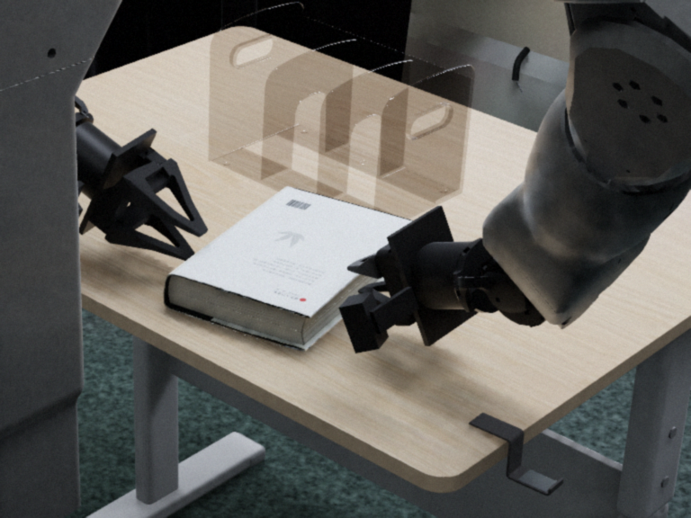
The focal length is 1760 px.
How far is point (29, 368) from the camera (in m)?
1.389
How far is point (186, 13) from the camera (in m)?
3.479
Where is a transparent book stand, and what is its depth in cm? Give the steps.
Pixel: (400, 131)
Opposite edges: (209, 80), (468, 134)
Span in pixels = sqrt((468 - 209)**2 + (134 - 80)**2) = 265 px
Actual span ~ 27.8 cm
Distance from the camera = focal length * actual span / span in pixels = 1760 * 27.8 / 265 = 184.6 cm
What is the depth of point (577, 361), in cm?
155.1
